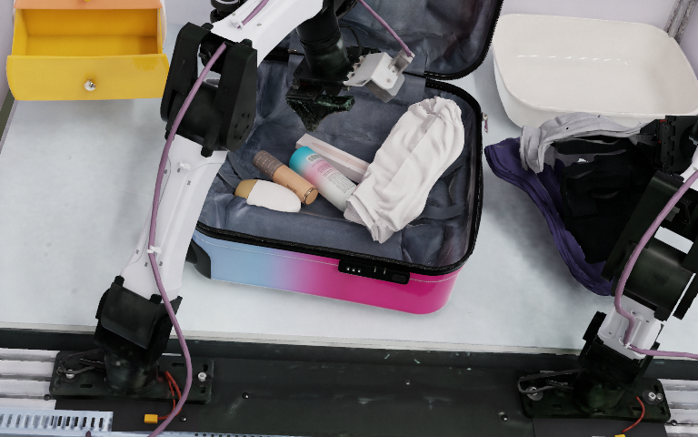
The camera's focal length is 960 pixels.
What's the distance between the tan cosmetic tube near (288, 175) and the white bottle near (262, 194) (meters)? Just the number. -> 0.06
The white clothing near (405, 184): how long (meters)? Just the number. -> 0.23
